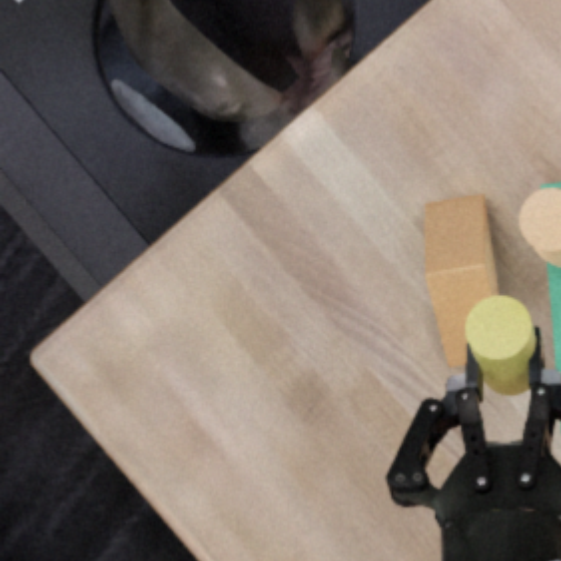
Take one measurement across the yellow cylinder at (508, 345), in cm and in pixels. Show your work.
True size ≈ 3.7 cm
Opposite edges: (469, 345), (534, 345)
Apparent size = 534 − 469 = 65 px
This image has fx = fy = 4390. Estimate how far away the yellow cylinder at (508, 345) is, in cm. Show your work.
Depth = focal length × true size / apparent size = 4390 × 3.7 / 65 = 249.9 cm
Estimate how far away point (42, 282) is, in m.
3.743
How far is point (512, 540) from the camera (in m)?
2.436
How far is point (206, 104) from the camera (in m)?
3.273
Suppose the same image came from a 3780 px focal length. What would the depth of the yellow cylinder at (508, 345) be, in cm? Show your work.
Depth = focal length × true size / apparent size = 3780 × 3.7 / 65 = 215.2 cm
